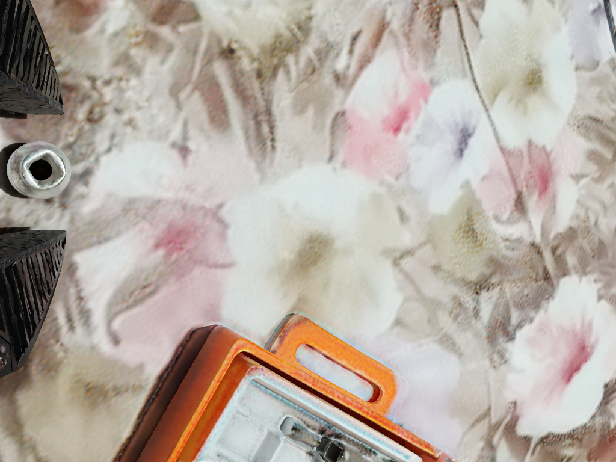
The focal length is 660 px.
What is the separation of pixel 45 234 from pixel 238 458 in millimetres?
103

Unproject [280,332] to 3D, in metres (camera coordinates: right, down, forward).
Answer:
(-0.010, 0.039, 0.249)

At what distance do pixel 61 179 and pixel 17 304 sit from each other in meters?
0.053

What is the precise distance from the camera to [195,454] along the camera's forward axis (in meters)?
0.215

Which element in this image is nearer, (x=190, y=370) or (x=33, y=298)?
(x=33, y=298)

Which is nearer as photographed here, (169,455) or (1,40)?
(1,40)

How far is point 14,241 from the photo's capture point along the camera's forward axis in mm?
167

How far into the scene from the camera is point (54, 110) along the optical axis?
183mm

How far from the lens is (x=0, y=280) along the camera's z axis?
0.473 feet

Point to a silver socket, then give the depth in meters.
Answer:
(28, 182), 0.189 meters

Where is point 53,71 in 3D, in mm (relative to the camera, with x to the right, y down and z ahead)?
(-68, -43, 176)

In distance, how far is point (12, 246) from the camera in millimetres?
158

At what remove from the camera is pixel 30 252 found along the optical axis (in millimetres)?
157

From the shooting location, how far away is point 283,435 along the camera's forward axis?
0.769 feet

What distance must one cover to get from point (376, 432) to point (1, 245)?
0.493 ft

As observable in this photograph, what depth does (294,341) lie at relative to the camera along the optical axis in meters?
0.251

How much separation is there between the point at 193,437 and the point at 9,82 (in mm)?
131
